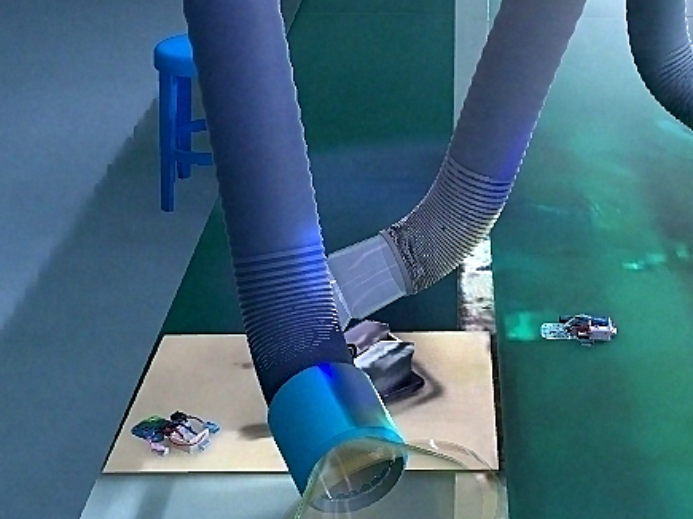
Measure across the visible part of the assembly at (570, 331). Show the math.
Actual size ≈ 8.8 cm
Endpoints: (542, 331), (616, 331)
Size in pixels = 616 − 542 = 74 px
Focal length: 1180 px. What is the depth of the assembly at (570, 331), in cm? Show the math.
Distance = focal length × actual size ÷ size in pixels = 1180 × 8.8 ÷ 74 = 140.3 cm
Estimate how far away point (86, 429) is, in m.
2.46
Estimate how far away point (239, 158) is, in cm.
92.0
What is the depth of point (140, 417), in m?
1.24
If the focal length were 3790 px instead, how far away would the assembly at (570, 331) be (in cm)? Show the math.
Distance = focal length × actual size ÷ size in pixels = 3790 × 8.8 ÷ 74 = 450.7 cm
